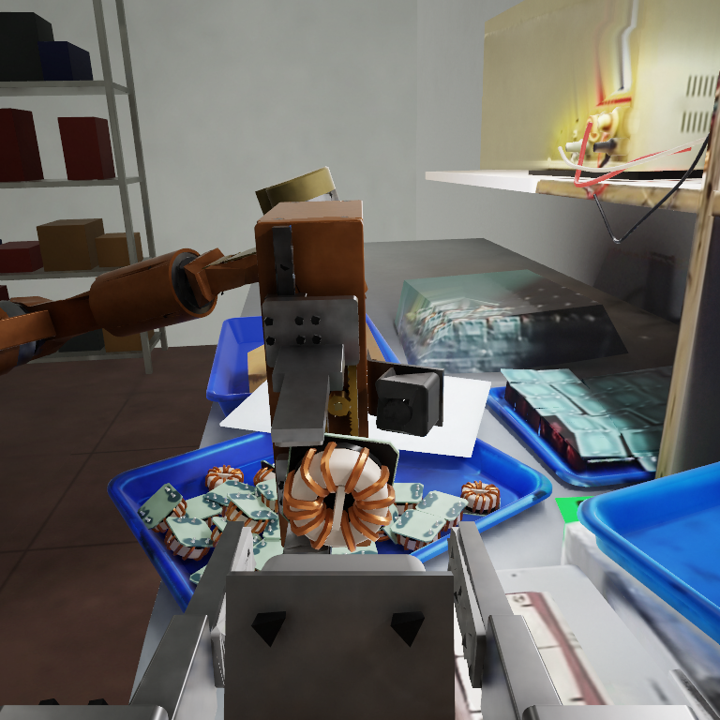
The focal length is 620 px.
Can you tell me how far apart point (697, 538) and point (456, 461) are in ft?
0.810

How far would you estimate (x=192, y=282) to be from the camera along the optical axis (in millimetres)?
491

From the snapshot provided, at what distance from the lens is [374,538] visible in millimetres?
196

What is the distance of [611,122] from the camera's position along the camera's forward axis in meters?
0.637

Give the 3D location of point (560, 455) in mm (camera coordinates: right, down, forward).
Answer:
(208, 99, 639)

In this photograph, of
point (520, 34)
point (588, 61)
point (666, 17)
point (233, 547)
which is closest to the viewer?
point (233, 547)

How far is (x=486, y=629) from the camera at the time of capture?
0.128m

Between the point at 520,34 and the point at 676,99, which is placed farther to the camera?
the point at 520,34

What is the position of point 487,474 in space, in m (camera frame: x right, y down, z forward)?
(0.124, 0.111, 0.597)

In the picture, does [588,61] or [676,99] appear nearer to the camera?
[676,99]

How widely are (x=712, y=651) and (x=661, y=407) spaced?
39.1 cm

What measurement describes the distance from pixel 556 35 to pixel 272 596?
853 millimetres

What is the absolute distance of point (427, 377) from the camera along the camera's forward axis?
26.2 cm

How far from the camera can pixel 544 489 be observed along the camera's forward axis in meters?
0.537

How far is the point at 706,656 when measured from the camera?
0.327 m

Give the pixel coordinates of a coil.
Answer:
[345, 472]

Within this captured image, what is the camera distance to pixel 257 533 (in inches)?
19.57

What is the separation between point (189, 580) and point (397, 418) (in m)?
0.285
